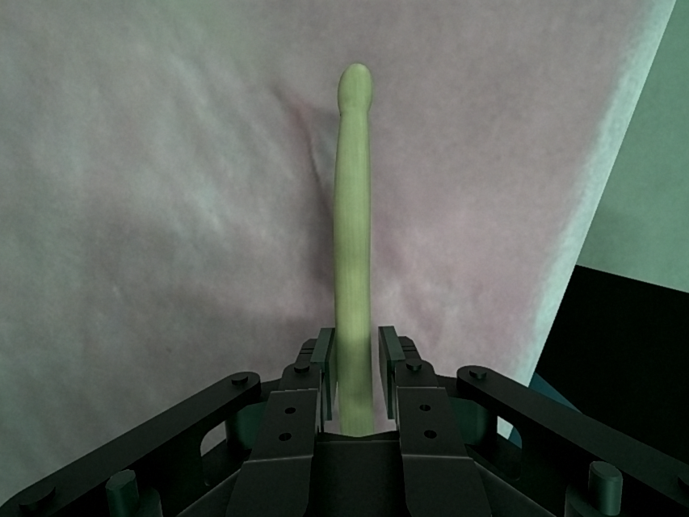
How far is point (x=39, y=77) located from the wooden stick seen at (x=345, y=230)?
A. 25 centimetres
B. 18 centimetres
C. 35 centimetres
B
Which lies at the greater depth: point (x=7, y=245) or the wooden stick seen at (x=345, y=230)?
A. the wooden stick seen at (x=345, y=230)
B. point (x=7, y=245)
B
Can you tell how far point (x=192, y=414) is from the camera?
A. 6 centimetres
B. 9 centimetres
C. 4 centimetres
D. 3 centimetres
B
How far off is point (x=39, y=77) from whoever took this picture?
A. 17 centimetres
B. 44 centimetres
C. 10 centimetres
D. 27 centimetres
A
What's the camera's distance to point (x=660, y=10)?
A. 7 centimetres
B. 10 centimetres
C. 25 centimetres
D. 16 centimetres
D
How far off is point (x=297, y=276) from point (x=660, y=10)?
A. 7 centimetres
B. 22 centimetres
C. 12 centimetres
D. 4 centimetres
B
